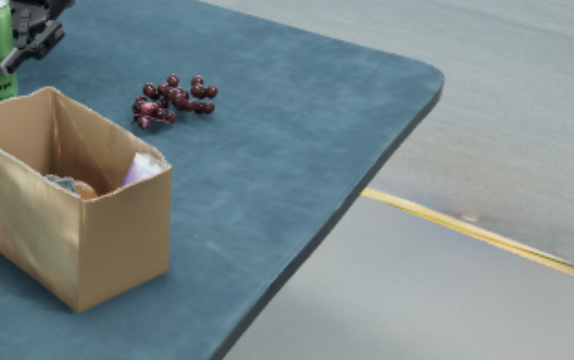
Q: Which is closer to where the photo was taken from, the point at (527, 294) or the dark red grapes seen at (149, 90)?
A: dark red grapes seen at (149, 90)
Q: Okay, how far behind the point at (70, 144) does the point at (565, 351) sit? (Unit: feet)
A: 3.3
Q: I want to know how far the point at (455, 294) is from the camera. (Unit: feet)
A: 7.9
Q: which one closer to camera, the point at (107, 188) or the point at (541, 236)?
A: point at (107, 188)
